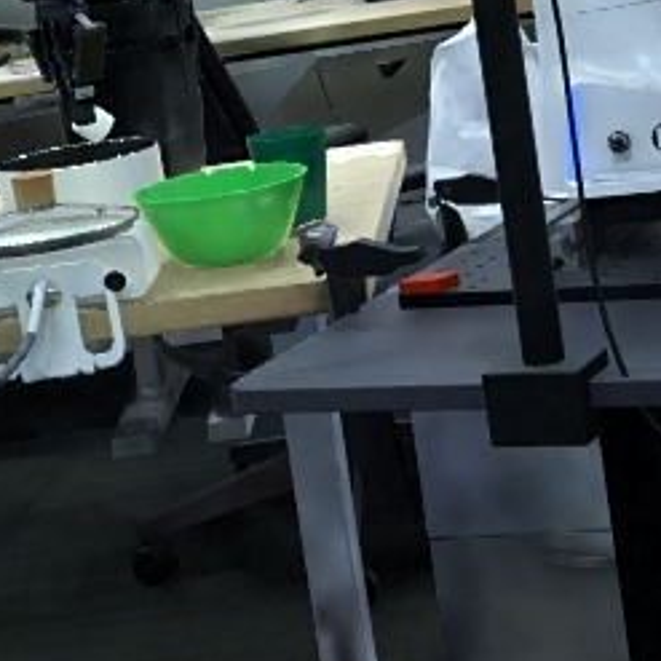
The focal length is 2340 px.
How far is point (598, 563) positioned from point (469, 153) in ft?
1.656

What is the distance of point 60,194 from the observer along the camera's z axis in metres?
2.221

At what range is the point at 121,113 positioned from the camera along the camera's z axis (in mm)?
2415

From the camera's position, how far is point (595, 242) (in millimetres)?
1892

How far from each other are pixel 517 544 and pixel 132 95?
65.4cm

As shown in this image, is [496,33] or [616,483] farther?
[616,483]

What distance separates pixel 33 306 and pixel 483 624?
2.908 ft

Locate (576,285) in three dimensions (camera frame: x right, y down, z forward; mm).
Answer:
(188, -35, 1808)

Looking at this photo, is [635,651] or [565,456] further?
[565,456]

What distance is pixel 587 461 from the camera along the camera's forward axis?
2.543 m

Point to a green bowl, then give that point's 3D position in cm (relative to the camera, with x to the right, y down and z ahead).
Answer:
[207, 236], at (-10.6, -8.1, 201.0)

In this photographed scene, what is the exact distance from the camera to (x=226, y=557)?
12.140 feet

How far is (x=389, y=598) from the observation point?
3395 millimetres

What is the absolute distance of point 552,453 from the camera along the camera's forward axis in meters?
2.551

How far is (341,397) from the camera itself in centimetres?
166.0

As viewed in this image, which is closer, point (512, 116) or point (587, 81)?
point (512, 116)

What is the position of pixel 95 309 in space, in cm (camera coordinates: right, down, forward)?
(-19.6, -1.8, 194.2)

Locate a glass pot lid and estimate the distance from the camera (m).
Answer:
[25, 226], 1.910 m

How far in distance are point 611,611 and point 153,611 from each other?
42.59 inches
